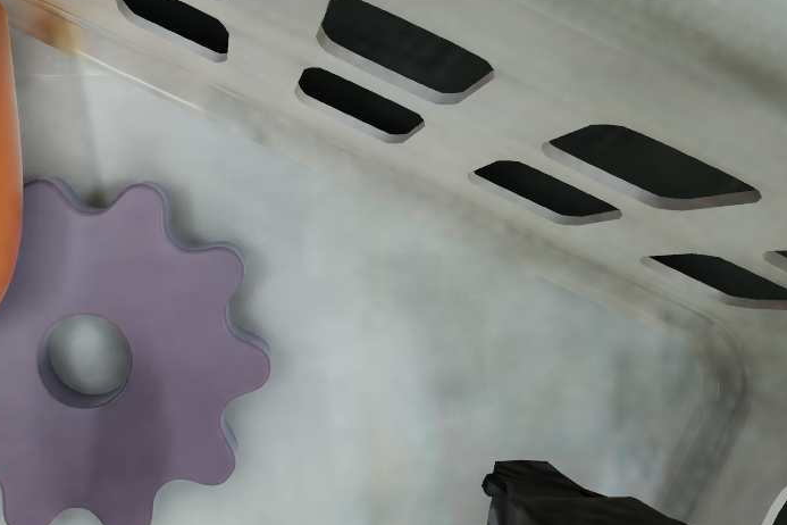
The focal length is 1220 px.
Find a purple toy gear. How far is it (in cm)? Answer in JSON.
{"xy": [25, 428], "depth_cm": 17.2}
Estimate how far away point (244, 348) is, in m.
0.172
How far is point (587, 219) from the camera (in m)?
0.155
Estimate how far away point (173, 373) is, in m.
0.172
